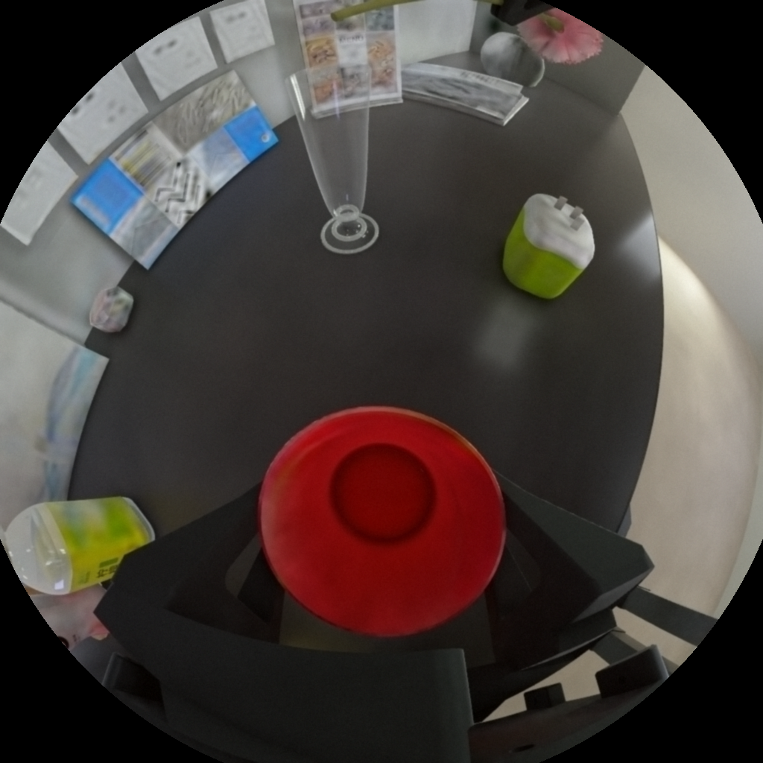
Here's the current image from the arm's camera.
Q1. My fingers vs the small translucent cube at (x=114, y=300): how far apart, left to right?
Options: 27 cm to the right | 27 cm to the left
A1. 27 cm to the left

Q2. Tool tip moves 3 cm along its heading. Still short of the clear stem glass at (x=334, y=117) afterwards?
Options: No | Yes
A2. Yes

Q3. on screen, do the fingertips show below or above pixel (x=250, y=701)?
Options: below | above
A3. above

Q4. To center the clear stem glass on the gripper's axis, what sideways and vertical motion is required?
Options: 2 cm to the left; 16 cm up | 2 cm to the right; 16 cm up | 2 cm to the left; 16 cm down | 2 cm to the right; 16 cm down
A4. 2 cm to the left; 16 cm up

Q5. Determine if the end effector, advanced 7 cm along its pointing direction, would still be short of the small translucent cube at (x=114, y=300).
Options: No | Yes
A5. Yes

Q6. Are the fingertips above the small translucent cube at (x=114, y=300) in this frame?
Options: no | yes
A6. no

